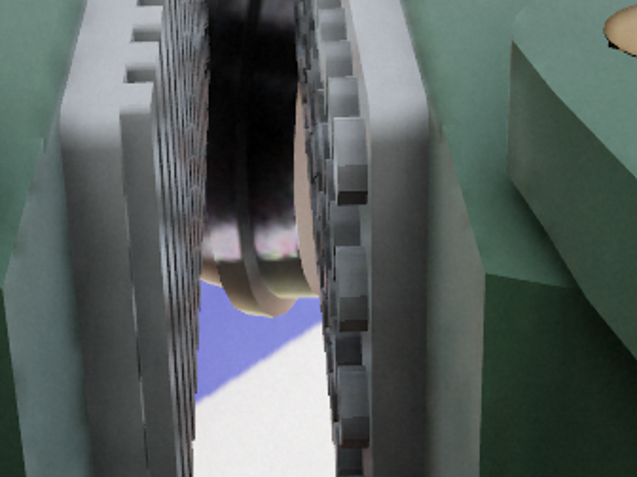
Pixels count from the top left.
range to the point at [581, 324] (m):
0.04
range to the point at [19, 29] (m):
0.06
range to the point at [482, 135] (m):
0.05
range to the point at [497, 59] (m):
0.06
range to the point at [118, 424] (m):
0.06
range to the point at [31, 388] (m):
0.05
